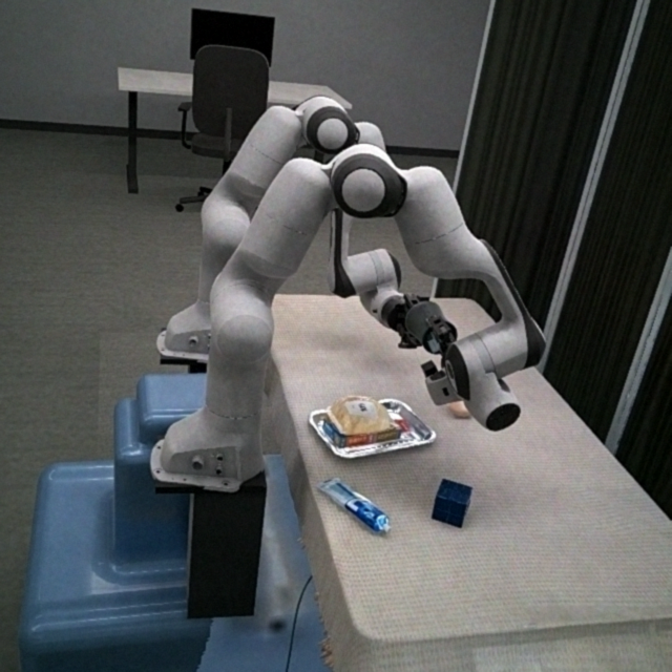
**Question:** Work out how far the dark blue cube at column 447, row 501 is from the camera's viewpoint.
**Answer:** Roughly 1.46 m

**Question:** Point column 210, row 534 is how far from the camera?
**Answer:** Roughly 1.55 m

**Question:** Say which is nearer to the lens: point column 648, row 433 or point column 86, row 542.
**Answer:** Point column 86, row 542

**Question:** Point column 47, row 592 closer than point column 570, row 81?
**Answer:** Yes

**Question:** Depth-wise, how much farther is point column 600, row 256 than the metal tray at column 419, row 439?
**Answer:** Roughly 0.67 m

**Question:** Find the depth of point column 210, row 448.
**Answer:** Roughly 1.46 m

